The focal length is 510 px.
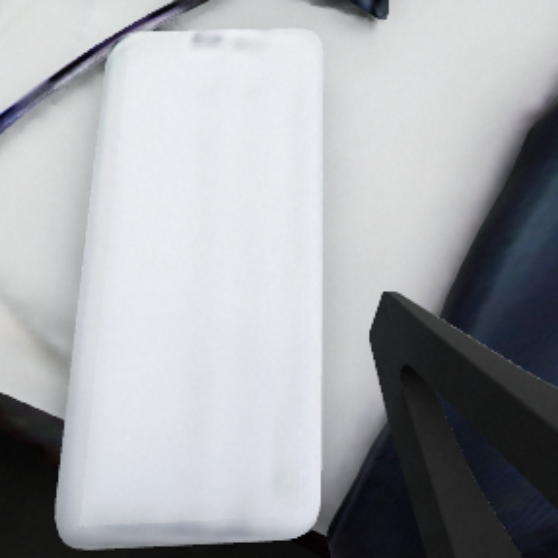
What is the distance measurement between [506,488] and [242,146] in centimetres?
11.2

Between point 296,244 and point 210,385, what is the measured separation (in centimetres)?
4.7

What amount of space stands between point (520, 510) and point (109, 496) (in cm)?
10.1

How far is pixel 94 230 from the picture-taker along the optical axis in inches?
5.60

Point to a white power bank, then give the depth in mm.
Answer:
(152, 444), 143 mm

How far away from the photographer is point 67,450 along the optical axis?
14.0 centimetres

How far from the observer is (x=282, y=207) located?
155 millimetres

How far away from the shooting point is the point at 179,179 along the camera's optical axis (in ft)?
0.48

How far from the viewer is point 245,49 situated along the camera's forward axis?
15.4 centimetres

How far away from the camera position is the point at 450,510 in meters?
0.10

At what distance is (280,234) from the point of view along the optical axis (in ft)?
0.51

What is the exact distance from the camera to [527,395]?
3.28 inches

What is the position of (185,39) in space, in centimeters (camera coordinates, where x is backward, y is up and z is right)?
(-15.0, 7.8, -3.0)

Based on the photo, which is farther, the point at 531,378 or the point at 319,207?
the point at 319,207

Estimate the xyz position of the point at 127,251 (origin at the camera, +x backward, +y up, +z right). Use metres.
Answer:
(-0.143, 0.009, -0.045)

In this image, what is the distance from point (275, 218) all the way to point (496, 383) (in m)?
0.08
